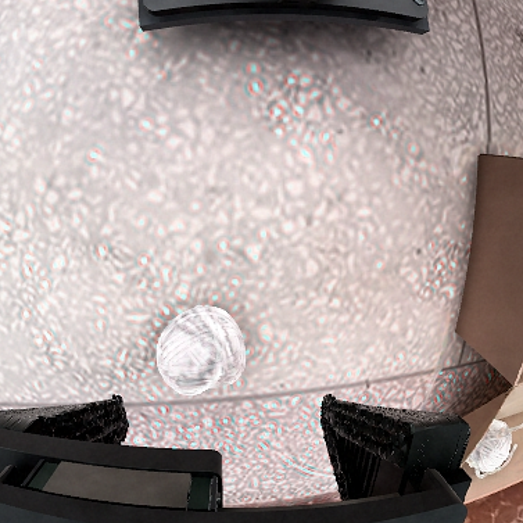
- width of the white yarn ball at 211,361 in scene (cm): 7.3
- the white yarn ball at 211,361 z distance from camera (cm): 25.4
